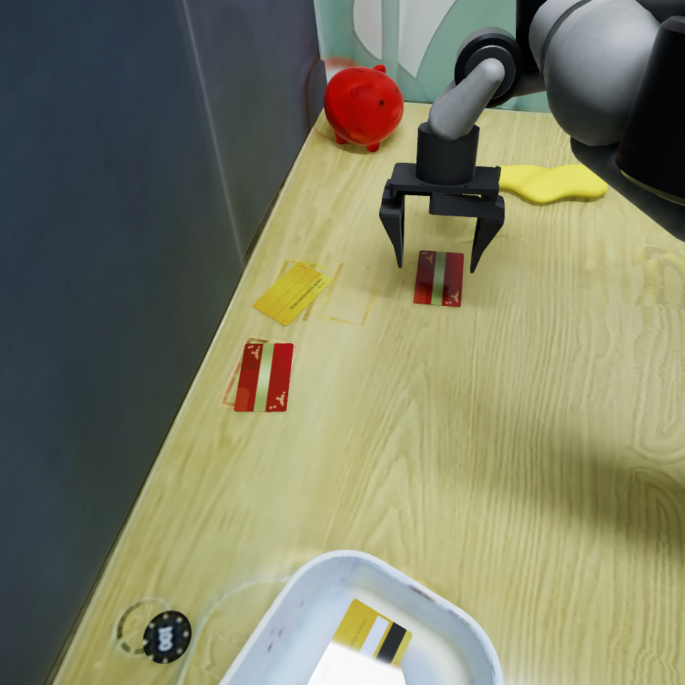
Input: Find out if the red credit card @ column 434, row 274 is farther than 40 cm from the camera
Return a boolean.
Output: true
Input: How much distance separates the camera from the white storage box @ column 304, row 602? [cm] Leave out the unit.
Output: 45.7
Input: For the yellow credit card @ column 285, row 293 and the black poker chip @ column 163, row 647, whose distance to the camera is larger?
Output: yellow credit card
